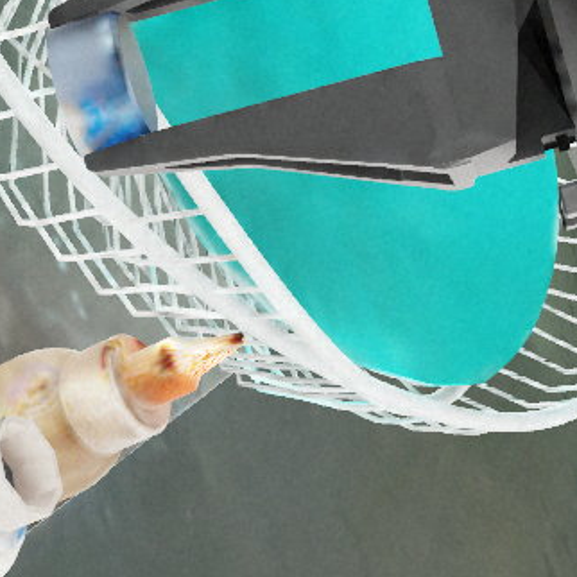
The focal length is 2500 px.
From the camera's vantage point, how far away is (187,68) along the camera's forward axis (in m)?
0.71

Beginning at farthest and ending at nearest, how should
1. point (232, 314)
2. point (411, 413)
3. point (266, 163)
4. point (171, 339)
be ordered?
point (411, 413), point (232, 314), point (171, 339), point (266, 163)

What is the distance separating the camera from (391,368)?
2.366ft

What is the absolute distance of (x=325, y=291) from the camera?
0.70 m

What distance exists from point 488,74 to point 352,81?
0.03 m

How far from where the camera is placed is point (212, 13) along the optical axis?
73.6 centimetres

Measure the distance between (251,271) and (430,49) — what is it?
18.3cm

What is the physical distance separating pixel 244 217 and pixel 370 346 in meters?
0.06

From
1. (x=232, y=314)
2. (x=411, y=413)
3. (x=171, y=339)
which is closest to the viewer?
(x=171, y=339)

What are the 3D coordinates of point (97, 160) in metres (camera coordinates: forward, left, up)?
(0.493, 0.038, 0.025)

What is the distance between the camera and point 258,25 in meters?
0.74

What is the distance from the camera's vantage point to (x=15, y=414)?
58.7 centimetres

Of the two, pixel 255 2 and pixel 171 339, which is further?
pixel 255 2

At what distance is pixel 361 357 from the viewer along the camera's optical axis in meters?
0.71

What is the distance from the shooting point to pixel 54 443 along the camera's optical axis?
586 millimetres

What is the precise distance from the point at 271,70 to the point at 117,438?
0.606 feet

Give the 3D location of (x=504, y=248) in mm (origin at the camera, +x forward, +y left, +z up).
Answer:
(800, -69, 13)

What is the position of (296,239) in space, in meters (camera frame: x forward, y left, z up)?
(0.704, -0.002, 0.014)

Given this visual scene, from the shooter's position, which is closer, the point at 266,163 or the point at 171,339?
the point at 266,163

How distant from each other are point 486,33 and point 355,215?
10.94 inches

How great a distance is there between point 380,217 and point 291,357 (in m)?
0.09

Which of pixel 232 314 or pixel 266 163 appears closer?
pixel 266 163

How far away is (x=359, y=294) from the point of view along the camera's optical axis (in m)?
0.72
